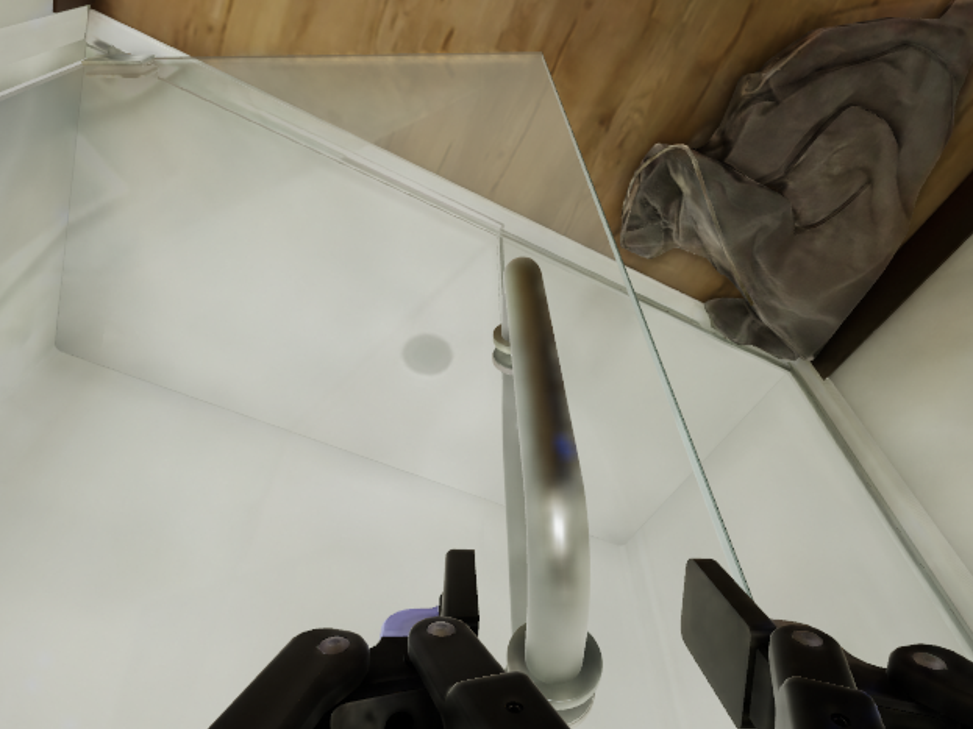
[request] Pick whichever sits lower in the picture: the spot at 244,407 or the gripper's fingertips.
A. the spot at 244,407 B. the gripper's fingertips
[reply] B
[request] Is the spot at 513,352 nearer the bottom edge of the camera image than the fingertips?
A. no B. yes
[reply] A
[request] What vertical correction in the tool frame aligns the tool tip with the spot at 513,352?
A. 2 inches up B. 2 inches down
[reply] A
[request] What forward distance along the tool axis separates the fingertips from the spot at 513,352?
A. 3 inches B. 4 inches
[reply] B
